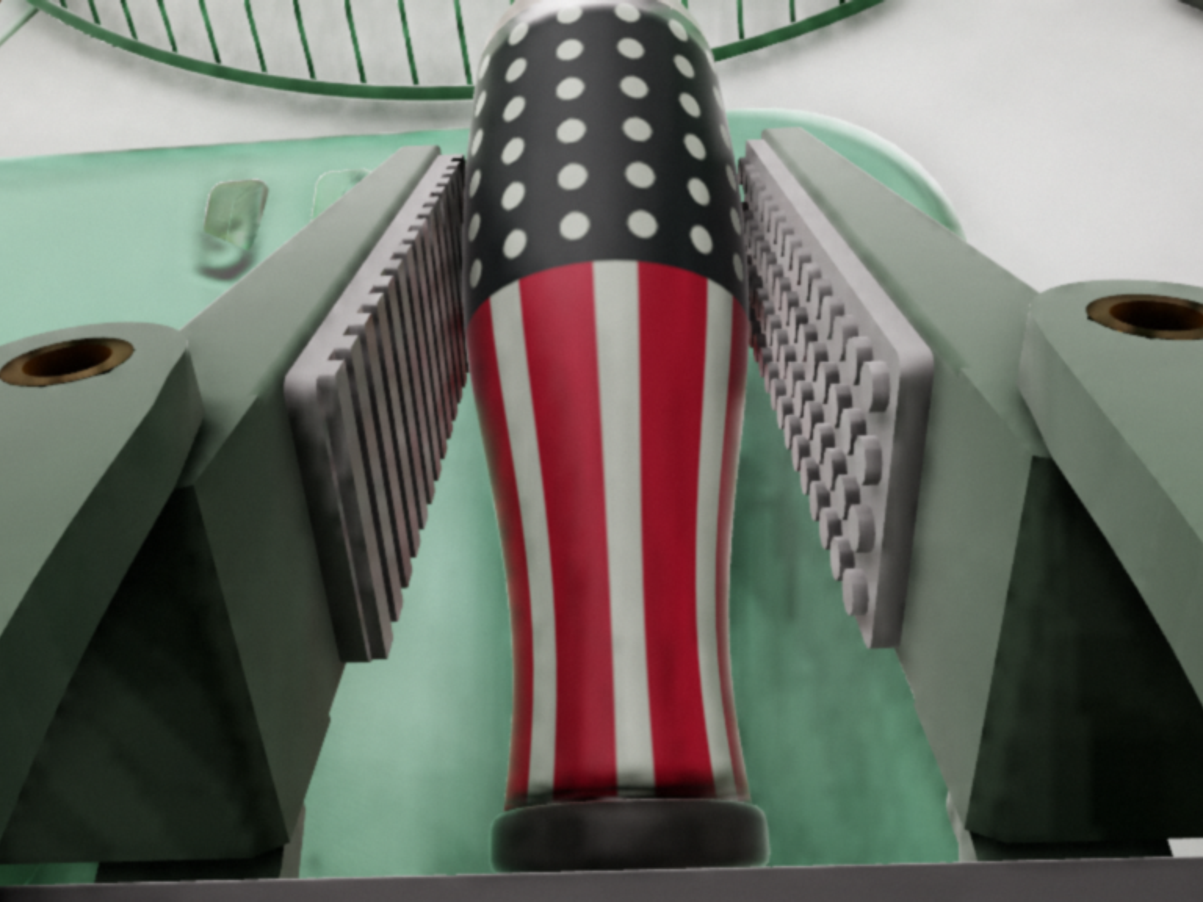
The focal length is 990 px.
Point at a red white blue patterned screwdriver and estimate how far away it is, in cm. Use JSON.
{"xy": [617, 268], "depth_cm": 9.7}
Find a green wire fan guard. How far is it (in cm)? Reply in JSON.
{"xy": [148, 50], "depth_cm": 22.0}
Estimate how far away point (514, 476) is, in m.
0.096
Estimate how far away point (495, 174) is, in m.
0.107
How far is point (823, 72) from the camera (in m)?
0.207
